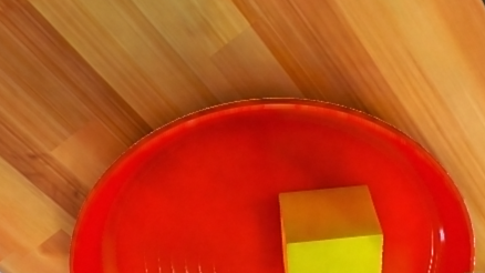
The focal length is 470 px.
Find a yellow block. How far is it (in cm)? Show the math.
Position in the image: (322, 270)
Opposite edges: (283, 254), (381, 245)
Span in the image = sqrt((381 - 283)**2 + (254 - 245)**2) = 98 px
True span ~ 4.1 cm
Distance from the camera = focal length * true span / span in the image = 470 * 4.1 / 98 = 19.7 cm
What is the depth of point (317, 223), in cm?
19.8
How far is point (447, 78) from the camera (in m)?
0.194
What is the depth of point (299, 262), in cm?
19.6
